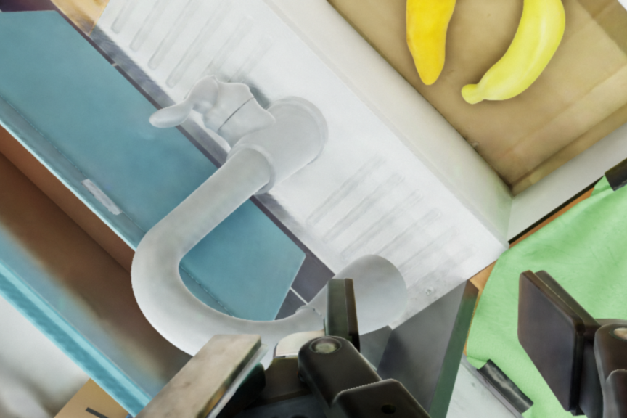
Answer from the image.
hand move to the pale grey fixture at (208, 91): 4 inches left, 2 inches up and 8 inches forward.
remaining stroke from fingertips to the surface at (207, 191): 6 inches.
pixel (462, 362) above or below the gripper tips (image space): Below.
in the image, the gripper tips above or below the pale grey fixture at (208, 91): Below.
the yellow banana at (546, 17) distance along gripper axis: 10 inches.
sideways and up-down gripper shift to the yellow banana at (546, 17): 5 inches right and 3 inches up.
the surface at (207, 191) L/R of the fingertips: Left.
